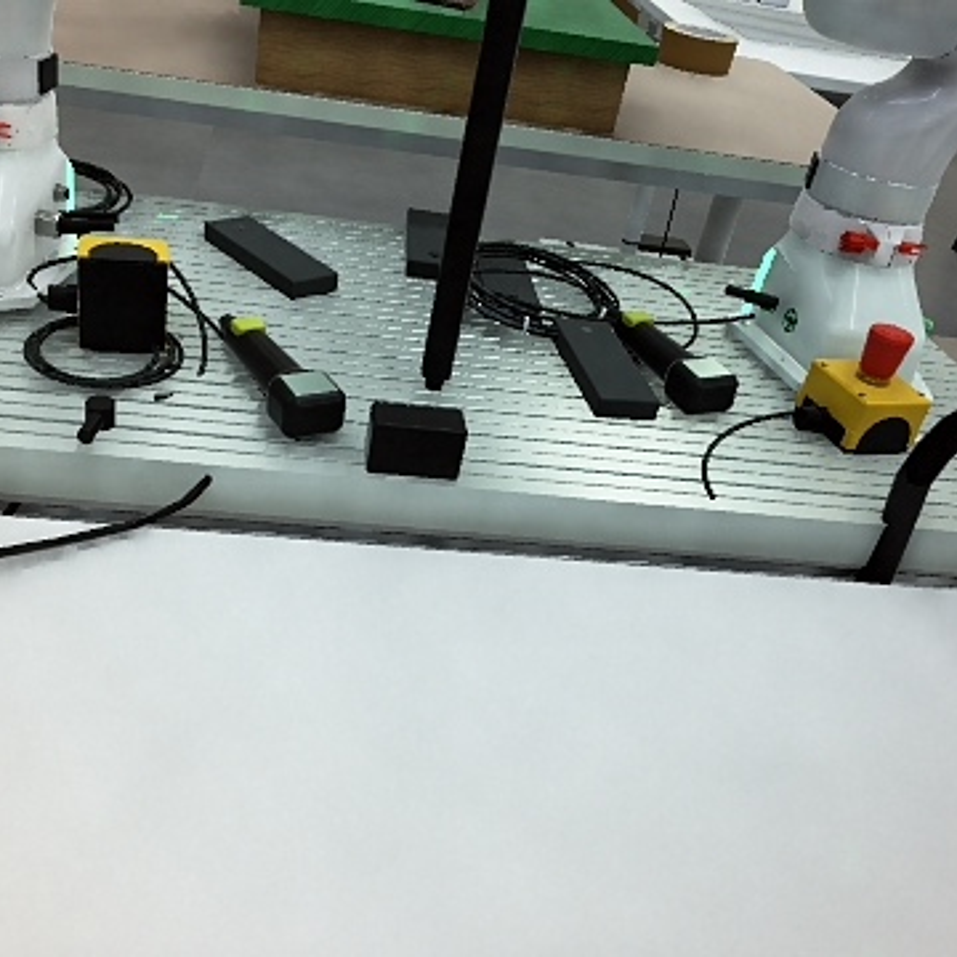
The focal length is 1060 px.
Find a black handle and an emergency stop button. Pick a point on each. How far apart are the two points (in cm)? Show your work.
Black handle: at (317, 392), depth: about 77.9 cm
Emergency stop button: at (886, 416), depth: about 89.5 cm
Gap in the image plane: about 47.3 cm
Depth gap = 89.5 - 77.9 = 11.6 cm
Straight-line distance = sqrt(gap in the image plane^2 + depth gap^2) = sqrt(47.3^2 + 11.6^2) = 48.7 cm
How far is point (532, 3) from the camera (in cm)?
121.7
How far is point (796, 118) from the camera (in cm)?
138.6
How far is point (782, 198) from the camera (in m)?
1.263
